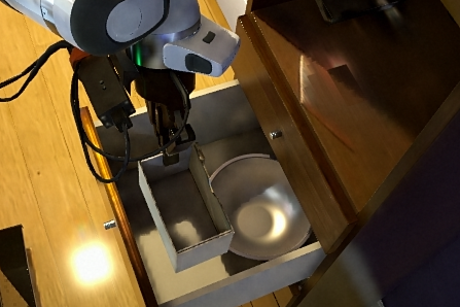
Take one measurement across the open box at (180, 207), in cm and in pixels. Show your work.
Actual size ≈ 9.1 cm
Opposite edges: (153, 218), (214, 194)
Size in pixels = sqrt((214 - 153)^2 + (218 - 194)^2) = 66 px
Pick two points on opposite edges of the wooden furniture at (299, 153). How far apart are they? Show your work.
Actual size ≈ 35.3 cm
Opposite edges: (235, 26), (343, 239)
Size in pixels = sqrt((343 - 235)^2 + (239 - 26)^2) = 239 px
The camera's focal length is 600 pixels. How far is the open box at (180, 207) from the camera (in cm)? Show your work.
Depth = focal length * actual size / size in pixels = 600 * 9.1 / 66 = 82.7 cm
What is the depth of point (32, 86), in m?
2.050
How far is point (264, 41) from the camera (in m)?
0.858
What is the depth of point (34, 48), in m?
2.124
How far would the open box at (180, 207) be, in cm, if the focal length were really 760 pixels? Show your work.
Depth = focal length * actual size / size in pixels = 760 * 9.1 / 66 = 104.8 cm
